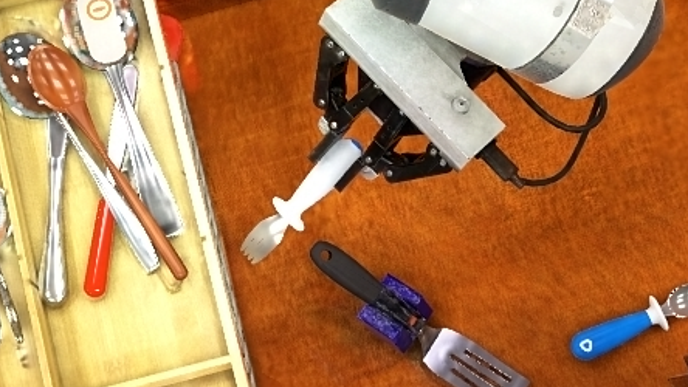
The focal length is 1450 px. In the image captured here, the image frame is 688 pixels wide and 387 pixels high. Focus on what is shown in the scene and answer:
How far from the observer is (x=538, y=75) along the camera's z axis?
0.84m

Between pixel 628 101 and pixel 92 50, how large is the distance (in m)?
0.49

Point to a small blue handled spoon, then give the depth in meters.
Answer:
(626, 328), 1.268 meters

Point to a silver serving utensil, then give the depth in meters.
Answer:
(14, 93), 1.207 meters

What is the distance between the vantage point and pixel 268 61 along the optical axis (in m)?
1.35

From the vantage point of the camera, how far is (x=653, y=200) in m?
1.31

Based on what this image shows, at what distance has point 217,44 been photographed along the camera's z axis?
136.0cm

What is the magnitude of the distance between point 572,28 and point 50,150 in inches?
21.39

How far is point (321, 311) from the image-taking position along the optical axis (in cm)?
128.6

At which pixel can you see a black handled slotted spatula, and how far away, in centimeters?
(406, 308), 124.8 centimeters

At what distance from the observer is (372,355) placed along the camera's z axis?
4.188 feet

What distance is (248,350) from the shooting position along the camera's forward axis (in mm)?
1278

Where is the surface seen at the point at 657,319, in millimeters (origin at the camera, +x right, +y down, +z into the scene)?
(272, 110, 1270)

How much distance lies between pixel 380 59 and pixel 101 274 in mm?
371

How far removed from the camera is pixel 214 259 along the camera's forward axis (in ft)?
3.76

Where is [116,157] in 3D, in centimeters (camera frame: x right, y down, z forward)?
(-18.9, -3.0, 119.7)

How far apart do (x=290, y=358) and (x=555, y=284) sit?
9.59 inches
